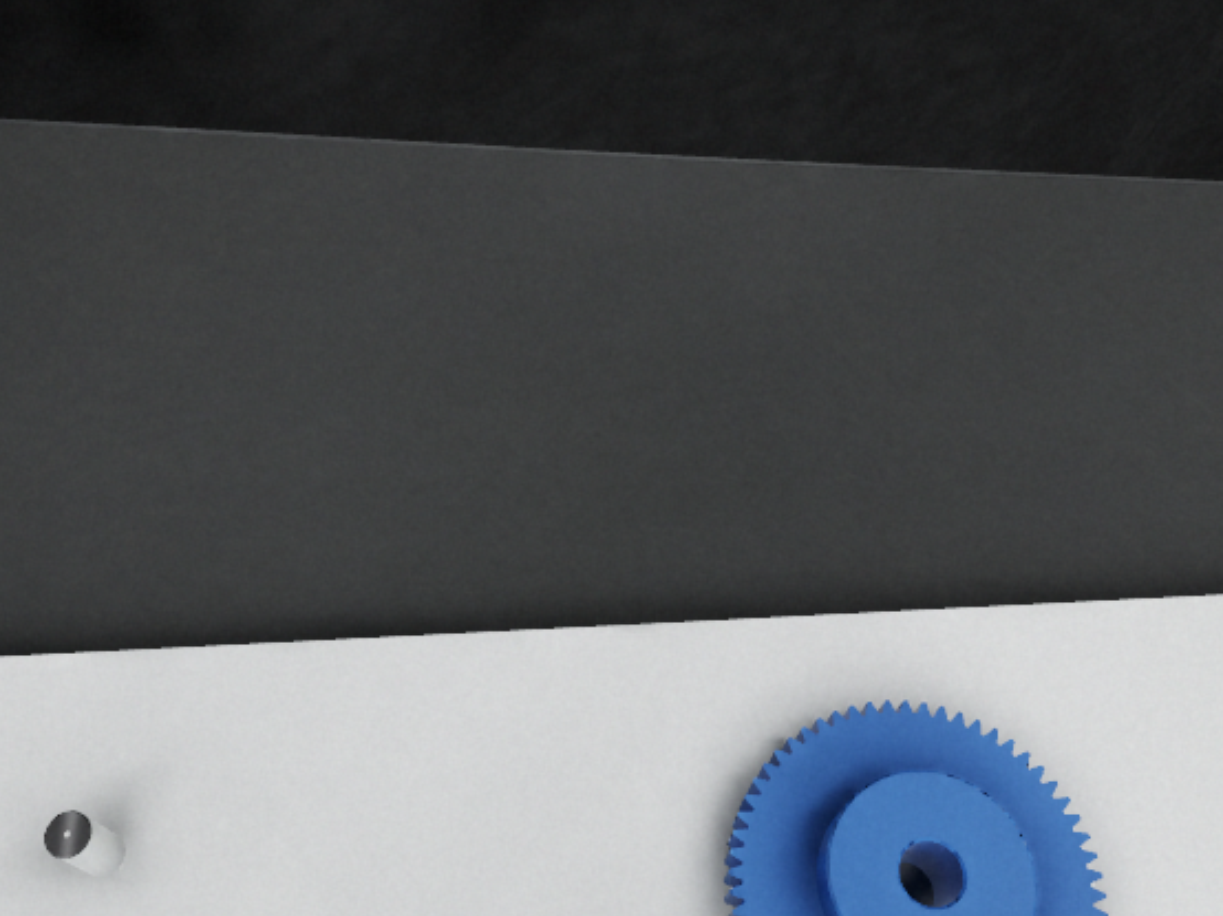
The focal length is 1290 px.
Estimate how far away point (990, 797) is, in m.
0.21
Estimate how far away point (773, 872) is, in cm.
21.8
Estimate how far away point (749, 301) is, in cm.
29.4
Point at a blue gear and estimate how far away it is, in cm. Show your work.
Pixel: (802, 861)
Endpoints: (732, 825), (1076, 825)
Size in the image = 1076 − 732 = 344 px
Actual size ≈ 5.9 cm
Distance from the camera = focal length × actual size / size in the image = 1290 × 5.9 / 344 = 22.1 cm
